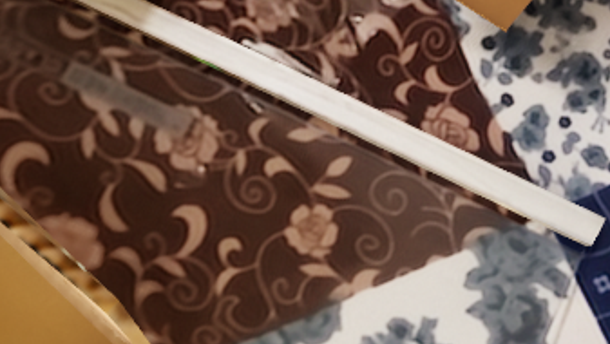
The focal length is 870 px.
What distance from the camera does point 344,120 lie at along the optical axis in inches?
14.56

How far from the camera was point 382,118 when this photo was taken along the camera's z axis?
1.215 ft

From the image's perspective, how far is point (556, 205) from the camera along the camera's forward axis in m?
0.367

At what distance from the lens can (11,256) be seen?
0.363 metres

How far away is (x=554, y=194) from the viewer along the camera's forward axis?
367 mm

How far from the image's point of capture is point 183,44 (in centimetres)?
37.3

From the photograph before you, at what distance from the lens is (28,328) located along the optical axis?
1.179 feet

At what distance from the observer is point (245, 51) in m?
0.373

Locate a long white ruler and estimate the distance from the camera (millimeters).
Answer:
(125, 8), 374 millimeters
